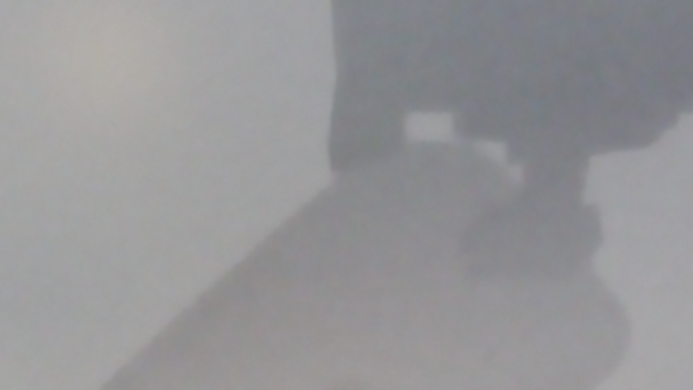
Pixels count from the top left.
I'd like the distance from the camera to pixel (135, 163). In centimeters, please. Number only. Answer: 20.7
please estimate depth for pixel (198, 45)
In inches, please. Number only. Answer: 7.5
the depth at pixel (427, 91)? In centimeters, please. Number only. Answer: 20.5
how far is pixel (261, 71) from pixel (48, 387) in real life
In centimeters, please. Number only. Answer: 19.1
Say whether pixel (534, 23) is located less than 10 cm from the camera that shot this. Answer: no
